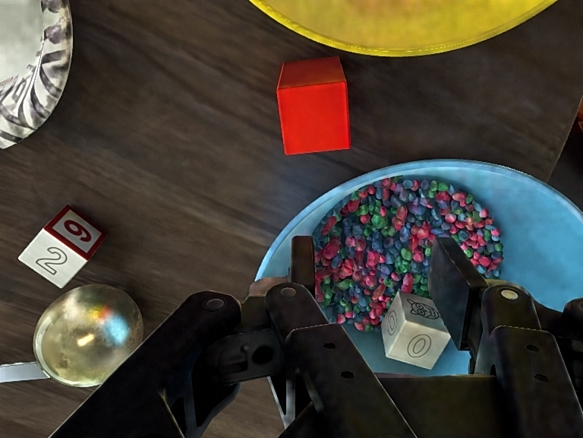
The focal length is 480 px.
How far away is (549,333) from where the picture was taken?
10.0cm

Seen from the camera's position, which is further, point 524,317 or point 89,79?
point 89,79

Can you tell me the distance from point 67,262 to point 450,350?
0.238 m

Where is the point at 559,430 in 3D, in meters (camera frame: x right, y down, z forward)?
(0.042, 0.033, 0.076)

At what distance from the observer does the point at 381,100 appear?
25.7cm

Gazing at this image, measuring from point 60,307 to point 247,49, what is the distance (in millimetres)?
184

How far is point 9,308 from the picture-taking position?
13.05 inches

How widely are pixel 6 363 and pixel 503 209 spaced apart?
1.168ft

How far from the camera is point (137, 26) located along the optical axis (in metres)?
0.243

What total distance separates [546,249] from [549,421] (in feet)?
0.645

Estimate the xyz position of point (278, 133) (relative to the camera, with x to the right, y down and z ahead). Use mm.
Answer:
(-7, -47, 267)

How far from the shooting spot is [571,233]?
224 mm

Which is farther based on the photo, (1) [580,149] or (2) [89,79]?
(1) [580,149]

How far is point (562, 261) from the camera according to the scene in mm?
244

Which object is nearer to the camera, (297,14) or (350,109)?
(297,14)

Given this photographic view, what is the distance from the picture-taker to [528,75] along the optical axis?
24.8 centimetres

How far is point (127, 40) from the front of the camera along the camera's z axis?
0.810 ft
